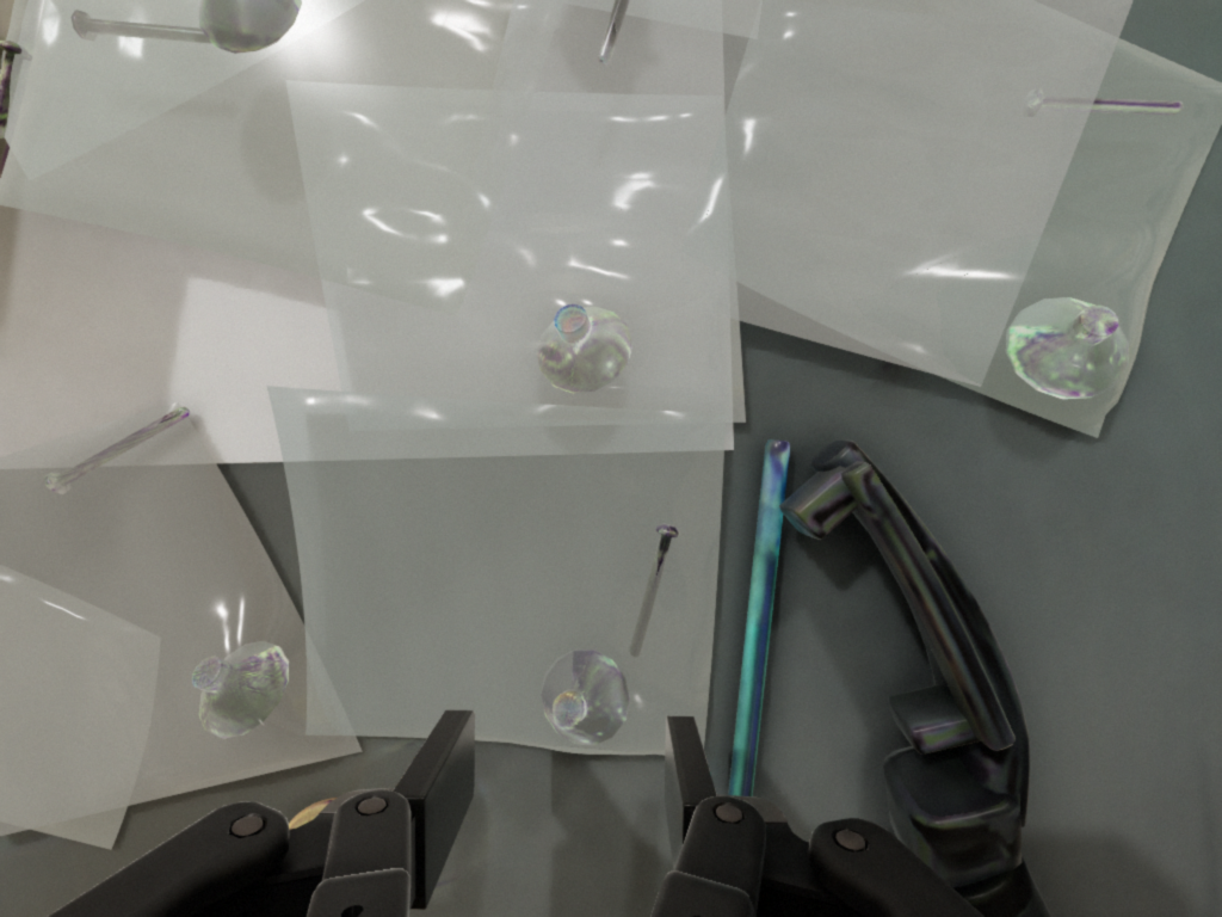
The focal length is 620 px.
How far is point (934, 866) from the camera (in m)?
0.162
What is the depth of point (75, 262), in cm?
18.6
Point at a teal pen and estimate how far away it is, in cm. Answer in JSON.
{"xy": [764, 574], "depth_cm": 18.0}
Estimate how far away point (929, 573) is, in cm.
15.0
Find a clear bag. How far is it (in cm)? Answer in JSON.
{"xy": [1084, 344], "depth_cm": 16.1}
